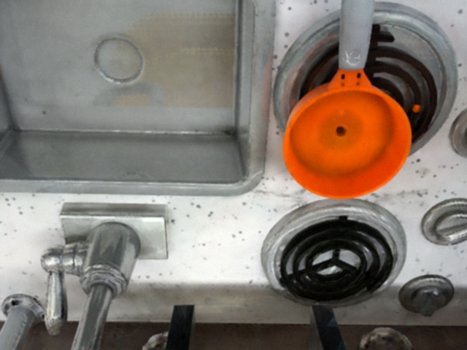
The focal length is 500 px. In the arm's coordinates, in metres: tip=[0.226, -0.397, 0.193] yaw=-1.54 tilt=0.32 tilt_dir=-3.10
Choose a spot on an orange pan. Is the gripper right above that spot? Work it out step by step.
Orange pan: pixel (360, 133)
Spot straight below the gripper: (240, 44)
Offset right in the picture ~ 0.088 m
Offset up in the picture ~ -0.038 m
Picture right, in the arm's axes = (cos(yaw), sin(yaw)) = (cos(-1.54), sin(-1.54)) = (0.031, -1.000)
Picture up, in the arm's axes = (-sin(yaw), cos(yaw)) = (1.000, 0.031)
Move = offset right * picture right + offset up * picture up = 0.088 * (0.031, -1.000) + (-0.038) * (1.000, 0.031) = (-0.035, -0.089) m
New position = tip + move = (0.226, -0.397) + (-0.035, -0.089) = (0.191, -0.486) m
Distance to move = sqrt((-0.035)**2 + (-0.089)**2) = 0.096 m
Lined up (within 0.02 m)? 0.096 >= 0.02, so no
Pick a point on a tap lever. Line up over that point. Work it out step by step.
Tap lever: pixel (56, 309)
Spot straight below the gripper: (240, 44)
Offset right in the picture ~ -0.151 m
Offset up in the picture ~ -0.175 m
Picture right, in the arm's axes = (cos(yaw), sin(yaw)) = (cos(-1.54), sin(-1.54)) = (0.031, -1.000)
Picture up, in the arm's axes = (-sin(yaw), cos(yaw)) = (1.000, 0.031)
Move = offset right * picture right + offset up * picture up = -0.151 * (0.031, -1.000) + (-0.175) * (1.000, 0.031) = (-0.180, 0.146) m
New position = tip + move = (0.226, -0.397) + (-0.180, 0.146) = (0.046, -0.251) m
Distance to move = sqrt((-0.180)**2 + 0.146**2) = 0.232 m
Lined up before moving (within 0.02 m)? 0.232 >= 0.02, so no
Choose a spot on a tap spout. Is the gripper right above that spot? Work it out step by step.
Tap spout: pixel (88, 340)
Spot straight below the gripper: (240, 44)
Offset right in the picture ~ -0.106 m
Offset up in the picture ~ -0.141 m
Picture right, in the arm's axes = (cos(yaw), sin(yaw)) = (cos(-1.54), sin(-1.54)) = (0.031, -1.000)
Picture up, in the arm's axes = (-sin(yaw), cos(yaw)) = (1.000, 0.031)
Move = offset right * picture right + offset up * picture up = -0.106 * (0.031, -1.000) + (-0.141) * (1.000, 0.031) = (-0.144, 0.102) m
New position = tip + move = (0.226, -0.397) + (-0.144, 0.102) = (0.082, -0.295) m
Distance to move = sqrt((-0.144)**2 + 0.102**2) = 0.176 m
Lined up (within 0.02 m)? 0.176 >= 0.02, so no
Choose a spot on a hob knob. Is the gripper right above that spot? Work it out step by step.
Hob knob: pixel (453, 230)
Spot straight below the gripper: (240, 44)
Offset right in the picture ~ 0.186 m
Offset up in the picture ~ -0.139 m
Picture right, in the arm's axes = (cos(yaw), sin(yaw)) = (cos(-1.54), sin(-1.54)) = (0.031, -1.000)
Picture up, in the arm's axes = (-sin(yaw), cos(yaw)) = (1.000, 0.031)
Move = offset right * picture right + offset up * picture up = 0.186 * (0.031, -1.000) + (-0.139) * (1.000, 0.031) = (-0.133, -0.190) m
New position = tip + move = (0.226, -0.397) + (-0.133, -0.190) = (0.093, -0.587) m
Distance to move = sqrt((-0.133)**2 + (-0.190)**2) = 0.232 m
Lined up (within 0.02 m)? 0.232 >= 0.02, so no
